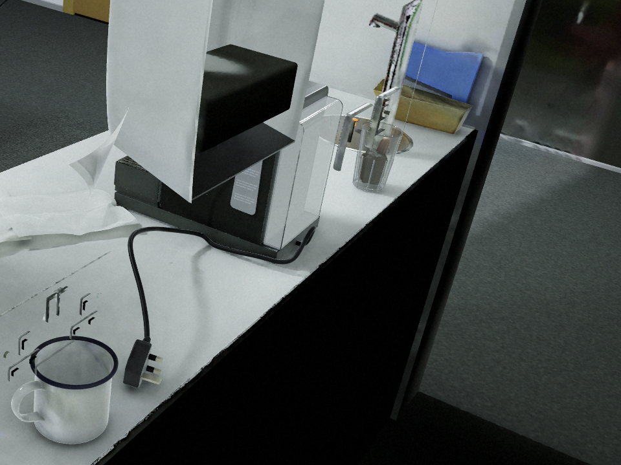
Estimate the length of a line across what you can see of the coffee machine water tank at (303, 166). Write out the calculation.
True span ≈ 22.5 cm
Endpoints: (286, 244), (318, 100)
Apparent span = √((318 - 286)² + (244 - 100)²) = 148 px
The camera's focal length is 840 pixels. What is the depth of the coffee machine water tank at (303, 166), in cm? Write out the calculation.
Depth = focal length · true span / apparent span = 840 · 22.5 / 148 = 127.7 cm
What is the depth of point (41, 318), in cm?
109.9
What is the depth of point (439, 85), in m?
2.013
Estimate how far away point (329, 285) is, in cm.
138.2
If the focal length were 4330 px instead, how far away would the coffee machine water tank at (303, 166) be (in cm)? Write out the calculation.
Depth = focal length · true span / apparent span = 4330 · 22.5 / 148 = 658.3 cm
